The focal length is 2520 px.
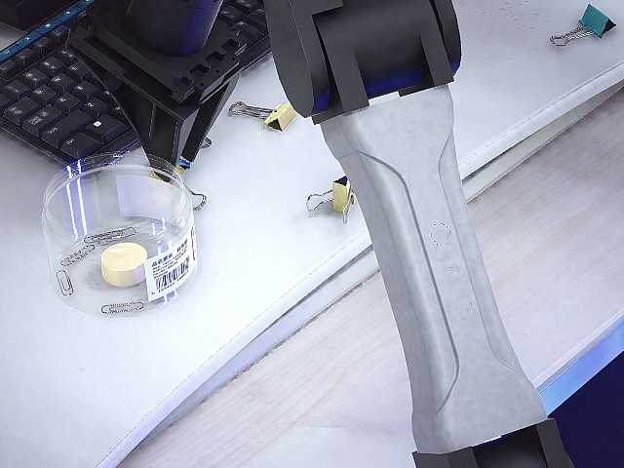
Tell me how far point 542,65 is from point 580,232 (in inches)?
5.75

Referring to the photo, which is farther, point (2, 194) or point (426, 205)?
point (2, 194)

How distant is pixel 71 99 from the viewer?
6.046ft

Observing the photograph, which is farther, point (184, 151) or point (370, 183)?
point (184, 151)

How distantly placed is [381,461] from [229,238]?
0.681ft

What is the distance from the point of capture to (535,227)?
1.83 m

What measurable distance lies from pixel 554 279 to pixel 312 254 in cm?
18.1

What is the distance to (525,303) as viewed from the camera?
1.76 meters

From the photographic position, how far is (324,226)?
1748 millimetres

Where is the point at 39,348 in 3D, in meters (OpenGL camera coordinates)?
(-0.180, -0.076, -1.659)

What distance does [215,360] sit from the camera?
1648mm

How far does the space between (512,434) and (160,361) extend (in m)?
0.32

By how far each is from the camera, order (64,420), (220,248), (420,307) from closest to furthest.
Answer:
(420,307), (64,420), (220,248)

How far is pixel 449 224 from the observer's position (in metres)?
1.38

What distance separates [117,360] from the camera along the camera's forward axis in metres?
1.65

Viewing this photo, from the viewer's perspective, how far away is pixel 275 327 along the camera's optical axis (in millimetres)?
1721

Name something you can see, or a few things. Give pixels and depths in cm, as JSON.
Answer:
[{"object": "yellow clip", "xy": [342, 199], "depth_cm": 175.0}, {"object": "teal clip", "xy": [595, 25], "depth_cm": 192.2}, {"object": "round transparent plastic box", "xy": [119, 266], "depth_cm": 165.0}]

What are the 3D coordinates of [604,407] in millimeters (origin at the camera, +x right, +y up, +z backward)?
(274, -162, -2361)
